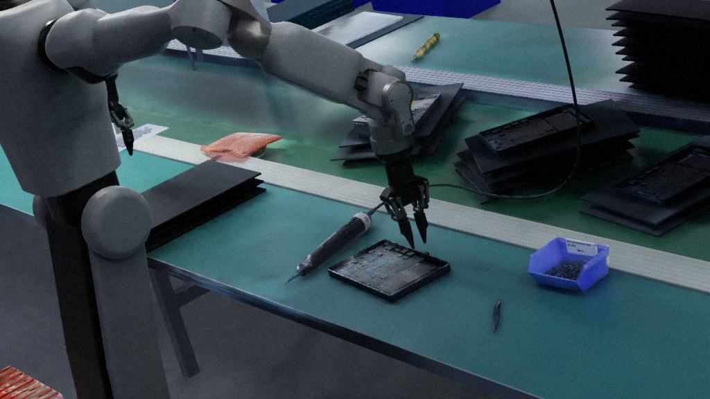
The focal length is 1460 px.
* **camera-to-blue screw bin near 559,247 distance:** 2.53 meters
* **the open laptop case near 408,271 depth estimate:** 2.64 meters
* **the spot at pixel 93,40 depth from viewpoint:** 2.56 meters
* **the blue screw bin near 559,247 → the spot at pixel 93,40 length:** 0.89 meters
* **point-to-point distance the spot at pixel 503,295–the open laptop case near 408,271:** 0.22 meters
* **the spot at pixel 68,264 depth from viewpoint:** 2.95 meters
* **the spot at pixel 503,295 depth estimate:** 2.49 meters
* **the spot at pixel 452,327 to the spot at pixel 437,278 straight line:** 0.20 meters
